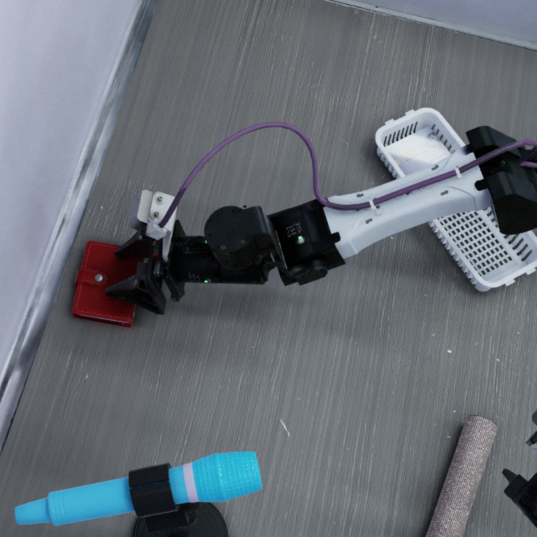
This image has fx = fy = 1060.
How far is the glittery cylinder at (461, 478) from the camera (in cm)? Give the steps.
Real size ≈ 3.8 cm
Endpoints: (447, 474), (478, 485)
Size in pixels = √((478 − 447)² + (485 − 474)²) = 33 px
Depth = focal length × real size ÷ size in pixels = 1060 × 3.8 ÷ 33 = 122.1 cm
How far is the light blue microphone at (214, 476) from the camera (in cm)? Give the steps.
Real size ≈ 4.4 cm
Endpoints: (209, 456), (221, 501)
Size in pixels = √((221 − 209)² + (501 − 456)²) = 47 px
Depth = focal length × real size ÷ size in pixels = 1060 × 4.4 ÷ 47 = 99.2 cm
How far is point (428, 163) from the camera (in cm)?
146.8
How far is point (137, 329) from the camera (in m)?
1.358
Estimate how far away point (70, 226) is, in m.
1.449
